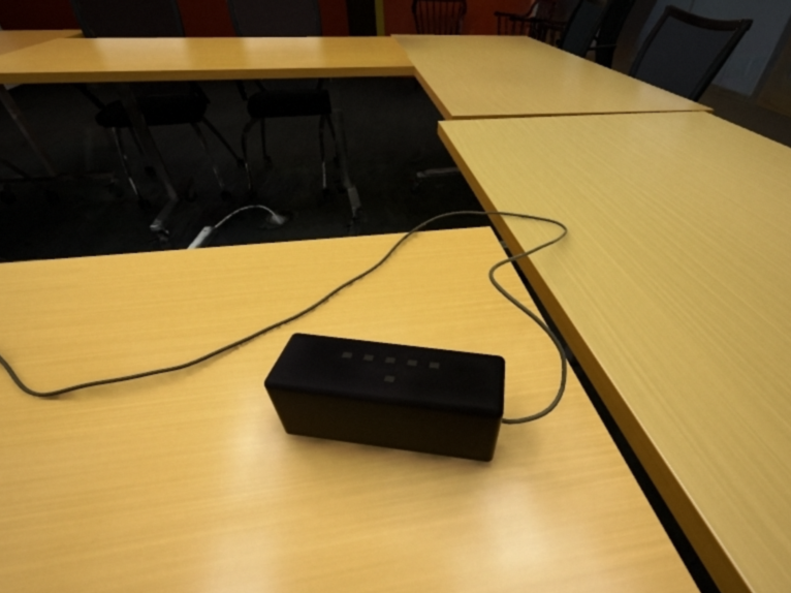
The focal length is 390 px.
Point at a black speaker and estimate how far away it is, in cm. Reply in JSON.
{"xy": [466, 391], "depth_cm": 29.3}
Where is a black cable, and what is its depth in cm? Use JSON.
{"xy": [532, 418], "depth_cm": 30.7}
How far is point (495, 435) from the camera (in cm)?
29.9
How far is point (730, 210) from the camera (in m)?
0.659
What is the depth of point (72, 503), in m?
0.300
